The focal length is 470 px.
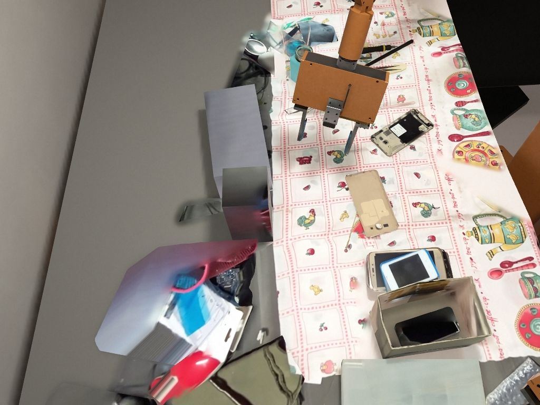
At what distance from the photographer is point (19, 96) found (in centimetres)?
119.0

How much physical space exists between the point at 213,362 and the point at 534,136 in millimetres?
811

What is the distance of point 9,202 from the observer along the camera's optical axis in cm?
112.5

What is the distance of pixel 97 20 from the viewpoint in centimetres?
171.9

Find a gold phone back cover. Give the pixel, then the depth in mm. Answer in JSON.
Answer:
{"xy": [378, 221], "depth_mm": 1007}

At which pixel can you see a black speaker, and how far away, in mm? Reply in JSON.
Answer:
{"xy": [237, 192], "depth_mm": 867}

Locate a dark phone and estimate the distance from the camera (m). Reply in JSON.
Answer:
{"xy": [428, 327], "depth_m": 0.881}

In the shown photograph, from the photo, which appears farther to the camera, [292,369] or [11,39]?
[11,39]

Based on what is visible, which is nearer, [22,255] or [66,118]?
[22,255]

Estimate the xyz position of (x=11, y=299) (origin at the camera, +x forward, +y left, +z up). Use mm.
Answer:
(1117, 617, -232)

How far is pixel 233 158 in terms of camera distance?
3.273 ft

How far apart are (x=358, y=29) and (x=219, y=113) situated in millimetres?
398

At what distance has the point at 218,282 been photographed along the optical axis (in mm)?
926

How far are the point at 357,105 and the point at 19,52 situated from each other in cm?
89.6

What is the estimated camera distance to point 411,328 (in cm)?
88.1

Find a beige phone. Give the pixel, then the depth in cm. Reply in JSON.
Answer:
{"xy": [375, 260], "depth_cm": 92.3}

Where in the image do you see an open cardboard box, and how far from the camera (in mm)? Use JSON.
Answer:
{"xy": [403, 307], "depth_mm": 913}

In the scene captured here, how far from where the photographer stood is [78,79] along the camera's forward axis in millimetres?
1533

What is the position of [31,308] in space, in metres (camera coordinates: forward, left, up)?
(1.198, 0.611, -0.272)

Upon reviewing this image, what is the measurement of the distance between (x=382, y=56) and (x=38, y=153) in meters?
0.95

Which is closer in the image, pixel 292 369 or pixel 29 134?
pixel 292 369

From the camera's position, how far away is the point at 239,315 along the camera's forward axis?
903 mm
